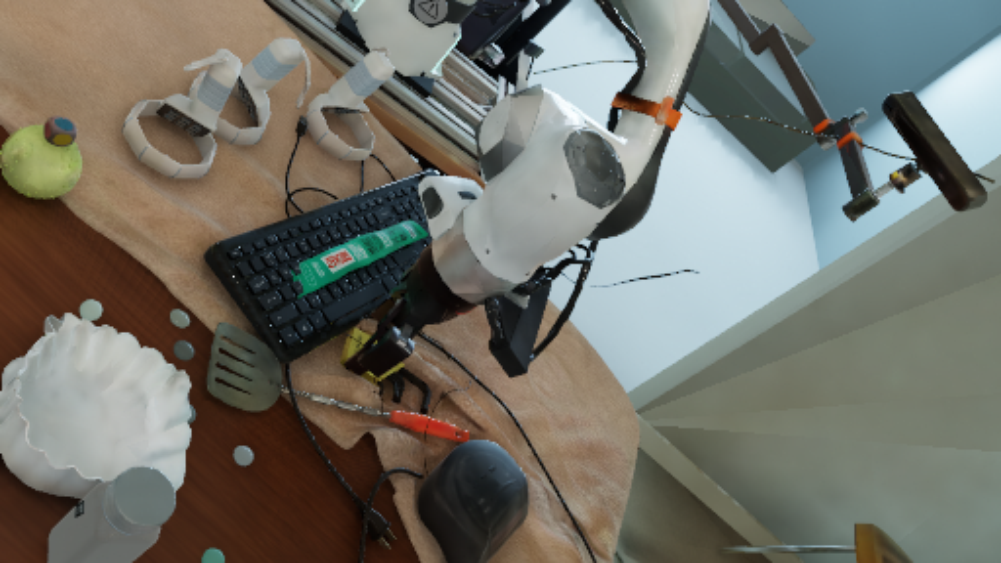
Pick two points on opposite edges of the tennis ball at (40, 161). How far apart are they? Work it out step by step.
Actual size ≈ 5.1 cm
Endpoints: (23, 194), (50, 143)
Apparent size = √((50 − 23)² + (194 − 143)²) = 58 px
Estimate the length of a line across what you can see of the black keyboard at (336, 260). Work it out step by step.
Actual size ≈ 14.3 cm
Endpoints: (318, 207), (359, 324)
Apparent size = √((359 − 318)² + (324 − 207)²) = 124 px
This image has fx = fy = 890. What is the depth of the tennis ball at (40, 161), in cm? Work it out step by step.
Depth = focal length × actual size / apparent size = 890 × 5.1 / 58 = 78.3 cm
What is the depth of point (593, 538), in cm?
104.6
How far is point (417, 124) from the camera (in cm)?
137.3
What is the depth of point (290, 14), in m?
1.263
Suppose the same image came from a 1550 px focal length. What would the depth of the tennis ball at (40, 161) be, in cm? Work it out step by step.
Depth = focal length × actual size / apparent size = 1550 × 5.1 / 58 = 136.3 cm
